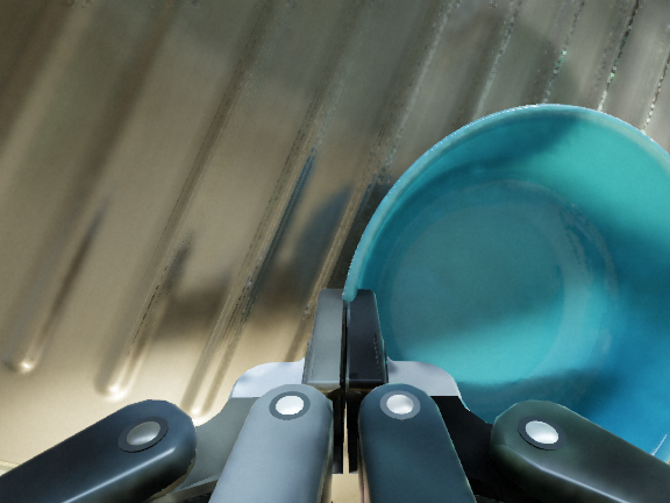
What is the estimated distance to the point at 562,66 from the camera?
6.90 inches

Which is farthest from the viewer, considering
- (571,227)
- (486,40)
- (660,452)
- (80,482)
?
(486,40)

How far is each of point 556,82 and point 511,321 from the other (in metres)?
0.114

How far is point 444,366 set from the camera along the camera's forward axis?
13.7 cm

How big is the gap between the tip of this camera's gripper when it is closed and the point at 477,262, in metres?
0.059

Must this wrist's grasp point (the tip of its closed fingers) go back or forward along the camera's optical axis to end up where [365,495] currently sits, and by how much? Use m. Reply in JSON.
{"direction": "back", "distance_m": 0.055}

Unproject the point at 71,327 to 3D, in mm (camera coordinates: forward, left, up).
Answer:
(134, 86, -25)

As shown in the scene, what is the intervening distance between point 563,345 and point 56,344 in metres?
0.177

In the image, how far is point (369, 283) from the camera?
0.125 meters

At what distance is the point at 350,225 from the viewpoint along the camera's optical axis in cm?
15.4

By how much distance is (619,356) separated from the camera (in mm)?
134

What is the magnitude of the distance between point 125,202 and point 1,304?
0.048 m

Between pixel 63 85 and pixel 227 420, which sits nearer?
pixel 227 420

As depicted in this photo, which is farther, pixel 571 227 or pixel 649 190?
pixel 571 227

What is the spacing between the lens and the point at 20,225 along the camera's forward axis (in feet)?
0.426

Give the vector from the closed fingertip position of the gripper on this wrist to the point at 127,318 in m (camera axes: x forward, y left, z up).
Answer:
(0.034, 0.074, -0.004)

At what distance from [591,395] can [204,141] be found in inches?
6.42

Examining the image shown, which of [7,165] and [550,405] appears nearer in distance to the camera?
[550,405]

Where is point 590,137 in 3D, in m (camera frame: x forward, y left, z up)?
(0.107, -0.071, 0.032)

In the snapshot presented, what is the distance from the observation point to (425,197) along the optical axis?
4.96 inches

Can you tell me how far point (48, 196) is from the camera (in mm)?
131

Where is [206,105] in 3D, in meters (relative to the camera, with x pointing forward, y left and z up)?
(0.141, 0.045, 0.052)

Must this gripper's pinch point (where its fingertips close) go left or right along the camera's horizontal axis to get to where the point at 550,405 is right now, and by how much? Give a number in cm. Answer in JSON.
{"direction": "right", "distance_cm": 2.7}

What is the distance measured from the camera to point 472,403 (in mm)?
139

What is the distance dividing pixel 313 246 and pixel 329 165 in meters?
0.032

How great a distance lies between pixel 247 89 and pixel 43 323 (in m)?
0.103

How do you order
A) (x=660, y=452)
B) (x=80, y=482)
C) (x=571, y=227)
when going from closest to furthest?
(x=80, y=482), (x=660, y=452), (x=571, y=227)
